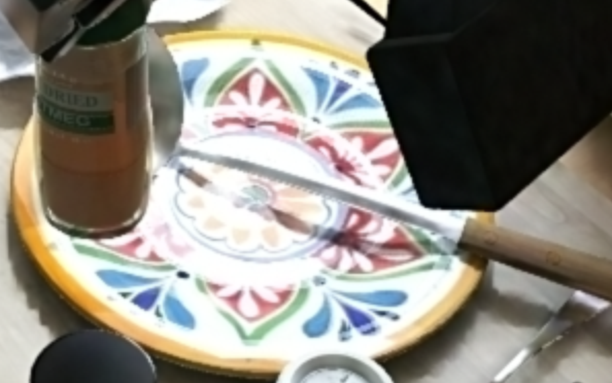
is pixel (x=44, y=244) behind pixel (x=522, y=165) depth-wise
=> yes
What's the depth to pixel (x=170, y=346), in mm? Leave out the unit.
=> 591
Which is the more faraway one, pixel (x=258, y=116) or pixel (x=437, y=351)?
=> pixel (x=258, y=116)
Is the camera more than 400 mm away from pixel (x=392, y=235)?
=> yes
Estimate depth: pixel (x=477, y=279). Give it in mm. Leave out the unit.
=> 653
